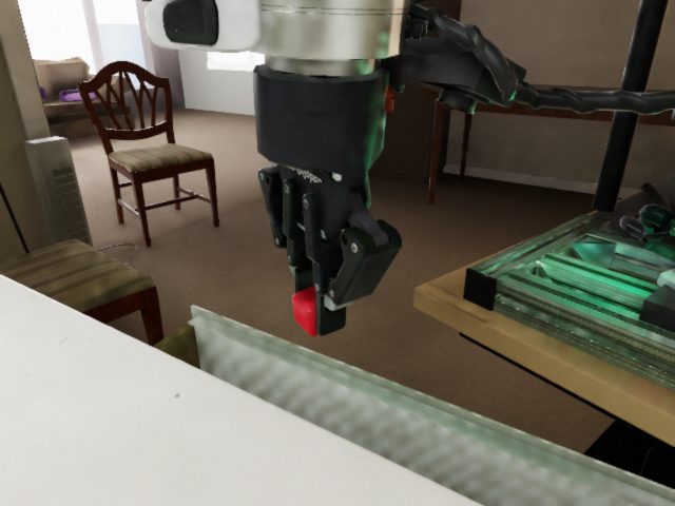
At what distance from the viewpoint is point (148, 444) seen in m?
0.25

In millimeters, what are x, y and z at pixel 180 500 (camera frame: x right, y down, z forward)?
(-74, 116, 221)

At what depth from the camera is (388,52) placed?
0.23 meters

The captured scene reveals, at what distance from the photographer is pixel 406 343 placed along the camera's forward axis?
1792 mm

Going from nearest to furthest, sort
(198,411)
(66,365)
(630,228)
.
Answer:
(198,411) → (66,365) → (630,228)

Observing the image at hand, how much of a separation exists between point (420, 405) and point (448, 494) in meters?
0.21

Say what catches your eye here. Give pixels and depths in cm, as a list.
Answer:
- red cube (307, 312): 32.2 cm

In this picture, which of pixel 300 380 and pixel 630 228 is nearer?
pixel 300 380

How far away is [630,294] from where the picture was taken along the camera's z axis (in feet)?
1.53

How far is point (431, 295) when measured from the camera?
1.783ft

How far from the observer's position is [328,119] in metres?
0.24

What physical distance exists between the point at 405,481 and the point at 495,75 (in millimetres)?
204

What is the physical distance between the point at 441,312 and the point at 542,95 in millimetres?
332

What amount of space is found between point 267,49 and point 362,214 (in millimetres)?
96

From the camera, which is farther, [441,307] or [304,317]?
[441,307]

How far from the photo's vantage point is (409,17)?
0.784 ft

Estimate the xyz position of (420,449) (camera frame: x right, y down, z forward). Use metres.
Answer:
(0.077, 0.182, 0.436)

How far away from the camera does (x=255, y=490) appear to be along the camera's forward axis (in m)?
0.23
